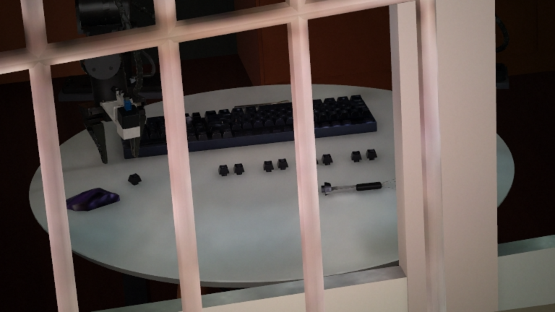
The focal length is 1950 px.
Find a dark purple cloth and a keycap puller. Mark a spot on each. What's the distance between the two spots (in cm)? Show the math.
Dark purple cloth: pixel (97, 196), depth ≈ 315.5 cm
Keycap puller: pixel (353, 187), depth ≈ 315.3 cm
Gap across the image ≈ 41.5 cm
Depth gap = 315.5 − 315.3 = 0.2 cm
Straight-line distance = √(gap across the image² + depth gap²) = √(41.5² + 0.2²) = 41.5 cm
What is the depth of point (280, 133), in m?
3.362
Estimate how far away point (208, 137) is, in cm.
335.9
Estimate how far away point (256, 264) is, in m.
2.934
